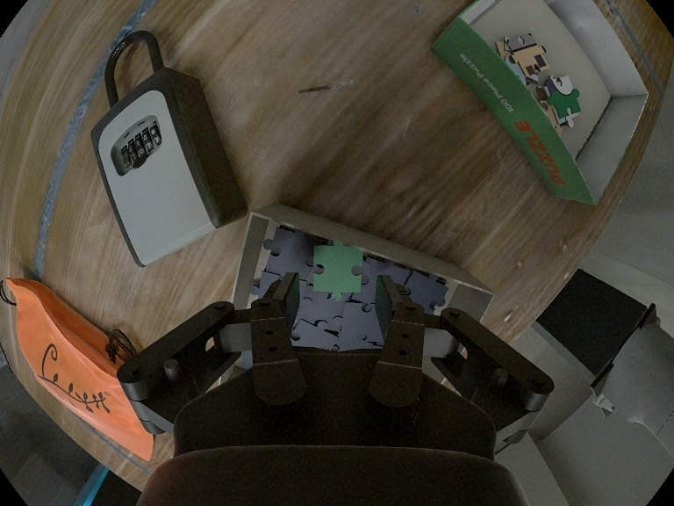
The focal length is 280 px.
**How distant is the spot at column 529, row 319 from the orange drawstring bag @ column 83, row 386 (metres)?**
I get 0.503 m.

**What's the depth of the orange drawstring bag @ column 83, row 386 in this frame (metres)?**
It's roughly 0.204 m from the lens.

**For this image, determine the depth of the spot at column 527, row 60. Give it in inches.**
It's roughly 5.4 in from the lens.

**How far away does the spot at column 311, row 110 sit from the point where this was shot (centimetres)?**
About 16.8 cm from the camera.

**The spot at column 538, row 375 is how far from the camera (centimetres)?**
About 6.2 cm from the camera.

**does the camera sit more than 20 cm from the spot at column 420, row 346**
no

